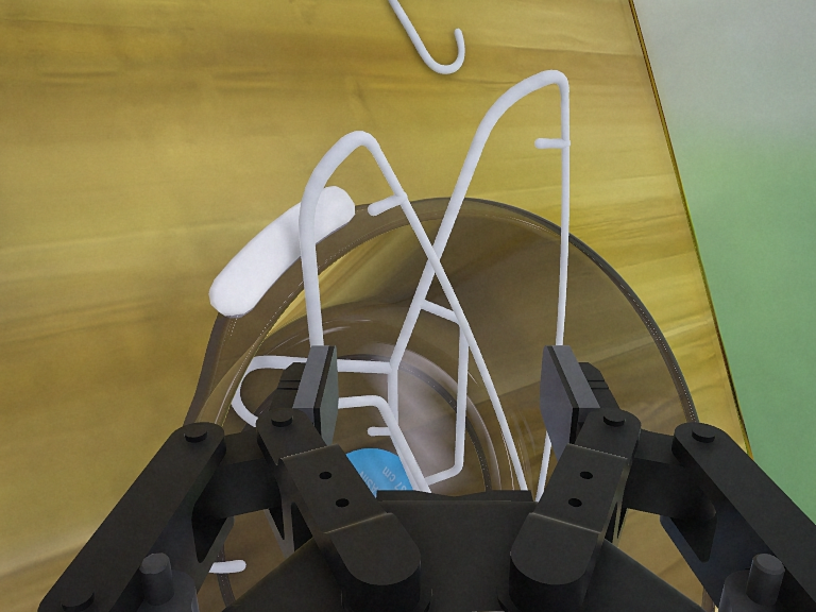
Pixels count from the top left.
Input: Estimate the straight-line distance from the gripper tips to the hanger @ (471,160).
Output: About 19.4 cm from the hanger @ (471,160).
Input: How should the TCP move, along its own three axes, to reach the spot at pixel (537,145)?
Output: 5.8 cm right, 3.1 cm up and 19.2 cm forward, relative to the hand.
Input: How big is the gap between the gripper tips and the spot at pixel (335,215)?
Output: Something like 16.1 cm.
